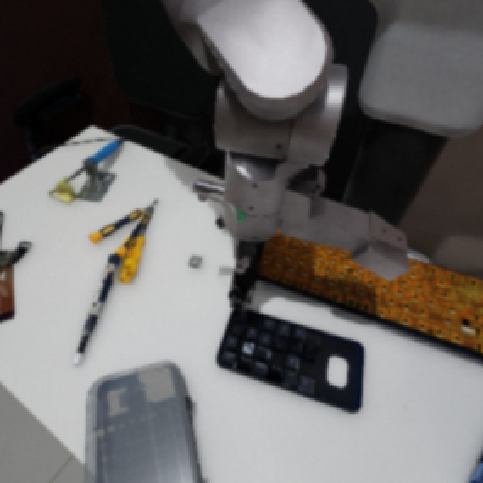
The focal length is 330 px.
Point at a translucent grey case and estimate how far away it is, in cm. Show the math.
Pixel: (122, 482)
Edge pixels: (85, 460), (197, 460)
Size in pixels = 197 − 85 = 112 px
Real size ≈ 10.6 cm
Depth = focal length × real size / size in pixels = 330 × 10.6 / 112 = 31.2 cm
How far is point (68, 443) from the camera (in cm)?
35.6
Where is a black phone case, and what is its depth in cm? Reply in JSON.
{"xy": [349, 394], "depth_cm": 37.6}
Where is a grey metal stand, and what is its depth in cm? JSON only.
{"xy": [90, 192], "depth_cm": 62.0}
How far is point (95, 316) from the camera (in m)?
0.441
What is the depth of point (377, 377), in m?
0.390
